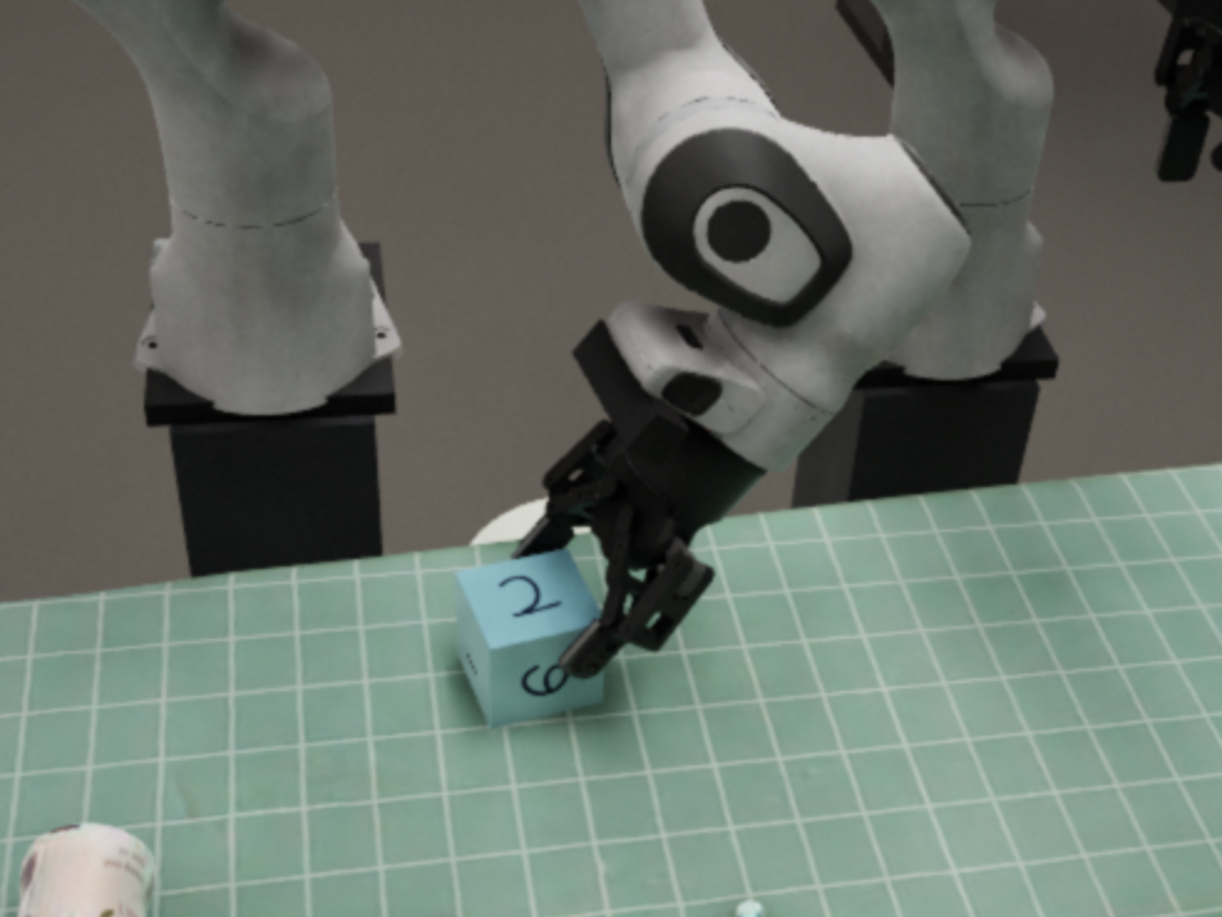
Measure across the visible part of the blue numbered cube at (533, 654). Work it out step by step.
True size ≈ 9.4 cm
Edges: (513, 559), (546, 715)
Size in pixels = √((546 − 513)² + (715 − 559)²) = 159 px
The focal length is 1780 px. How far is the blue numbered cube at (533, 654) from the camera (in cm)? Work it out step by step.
Distance = focal length × true size ÷ size in pixels = 1780 × 9.4 ÷ 159 = 105.2 cm
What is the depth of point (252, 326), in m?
1.203
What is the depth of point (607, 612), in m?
0.991
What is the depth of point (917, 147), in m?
1.248
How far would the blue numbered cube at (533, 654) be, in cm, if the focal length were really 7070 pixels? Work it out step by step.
Distance = focal length × true size ÷ size in pixels = 7070 × 9.4 ÷ 159 = 418.0 cm
